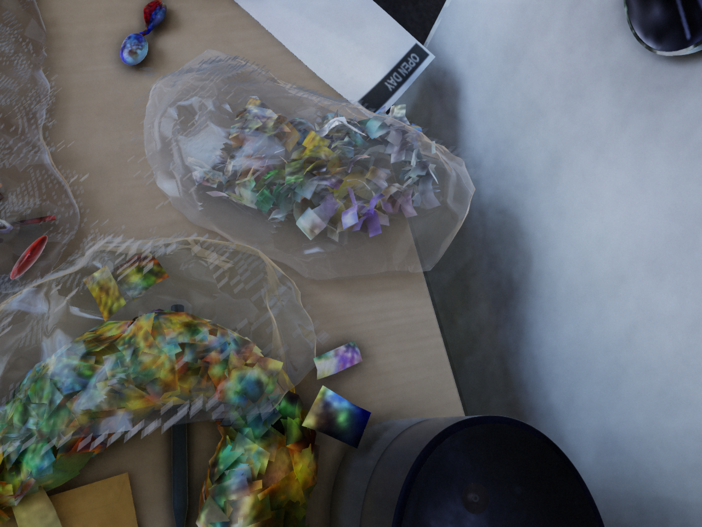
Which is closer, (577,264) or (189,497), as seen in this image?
(189,497)

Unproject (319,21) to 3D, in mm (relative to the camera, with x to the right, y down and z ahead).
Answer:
(-27, -203, 461)

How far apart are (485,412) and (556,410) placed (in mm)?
135

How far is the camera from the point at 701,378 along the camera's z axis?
1.007 ft

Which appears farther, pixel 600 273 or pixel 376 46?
pixel 376 46

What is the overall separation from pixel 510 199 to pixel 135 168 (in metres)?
0.295

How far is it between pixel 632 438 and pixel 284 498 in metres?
0.237

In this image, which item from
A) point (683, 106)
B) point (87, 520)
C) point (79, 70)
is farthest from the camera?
point (79, 70)

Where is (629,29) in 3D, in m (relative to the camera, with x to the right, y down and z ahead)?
(0.158, -0.132, 0.310)

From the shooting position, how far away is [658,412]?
0.343 metres

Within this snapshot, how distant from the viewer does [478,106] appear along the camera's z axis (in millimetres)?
478

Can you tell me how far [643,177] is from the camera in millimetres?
320

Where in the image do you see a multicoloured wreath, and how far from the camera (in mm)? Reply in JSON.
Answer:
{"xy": [86, 346], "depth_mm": 282}

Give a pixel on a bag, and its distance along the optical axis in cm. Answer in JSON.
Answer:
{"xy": [371, 216], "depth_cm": 35.7}

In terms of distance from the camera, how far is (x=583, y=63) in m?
0.349

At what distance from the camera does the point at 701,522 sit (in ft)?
1.071

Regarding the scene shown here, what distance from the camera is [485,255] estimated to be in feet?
1.690

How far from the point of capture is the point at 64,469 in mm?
302

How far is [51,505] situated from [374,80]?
1.220 ft
